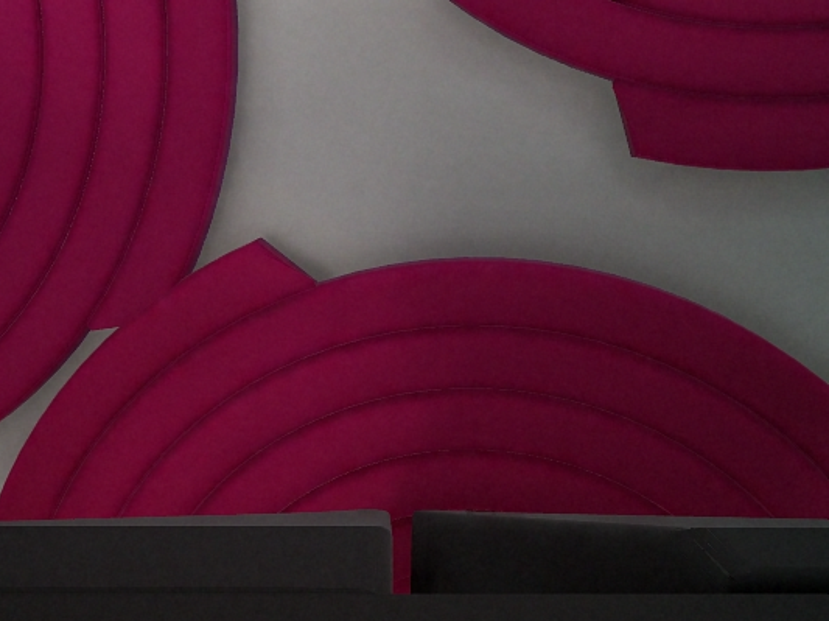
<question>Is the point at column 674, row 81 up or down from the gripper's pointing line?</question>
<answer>up</answer>
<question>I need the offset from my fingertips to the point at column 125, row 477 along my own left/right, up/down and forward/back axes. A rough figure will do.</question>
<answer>3 cm to the left, 1 cm up, 1 cm forward</answer>
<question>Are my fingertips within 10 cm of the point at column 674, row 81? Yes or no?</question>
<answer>yes</answer>
